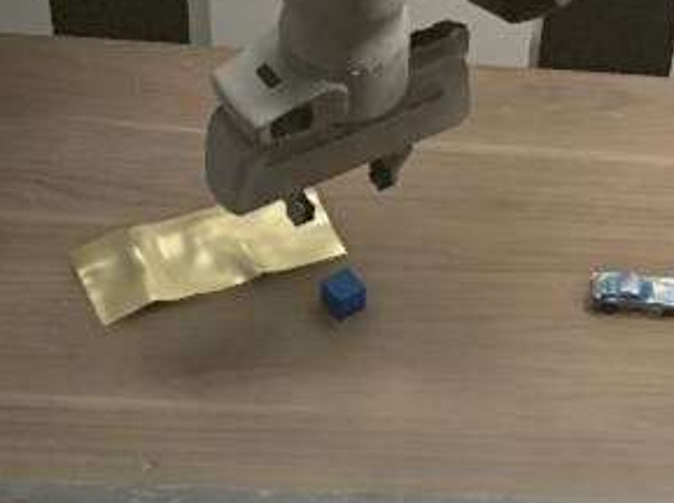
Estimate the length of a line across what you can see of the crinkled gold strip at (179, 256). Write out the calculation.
True size ~ 19.6 cm
Endpoints: (83, 285), (325, 213)
Size in pixels = sqrt((325 - 83)**2 + (285 - 213)**2) = 252 px
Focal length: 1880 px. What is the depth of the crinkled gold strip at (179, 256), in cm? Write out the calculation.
Distance = focal length * true size / size in pixels = 1880 * 19.6 / 252 = 146.2 cm
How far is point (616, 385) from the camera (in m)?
1.415
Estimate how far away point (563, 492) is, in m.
1.342
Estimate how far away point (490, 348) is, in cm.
142.8
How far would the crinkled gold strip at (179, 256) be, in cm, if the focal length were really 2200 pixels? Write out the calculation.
Distance = focal length * true size / size in pixels = 2200 * 19.6 / 252 = 171.1 cm
